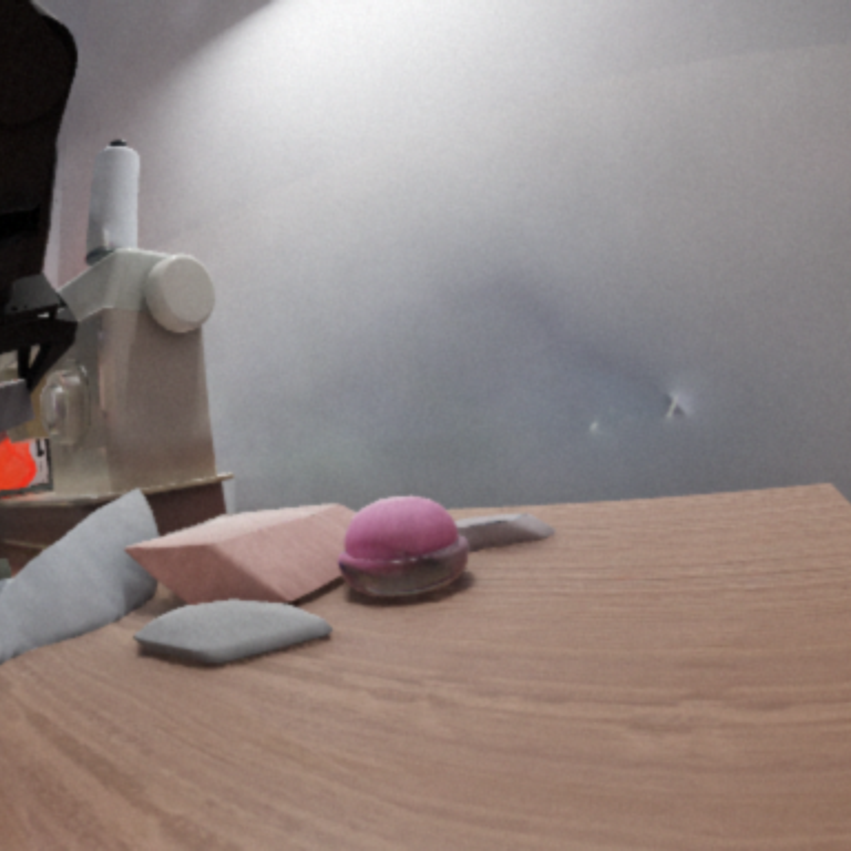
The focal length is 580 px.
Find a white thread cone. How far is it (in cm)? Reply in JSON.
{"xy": [109, 218], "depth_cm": 43.1}
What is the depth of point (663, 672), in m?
0.153
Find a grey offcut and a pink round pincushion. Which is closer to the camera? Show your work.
Grey offcut: pixel (284, 623), depth ~ 21.9 cm
Pink round pincushion: pixel (377, 566), depth ~ 26.3 cm
Depths: 21.9 < 26.3
Answer: grey offcut
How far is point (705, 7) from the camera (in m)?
0.515
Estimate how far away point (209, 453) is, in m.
0.491
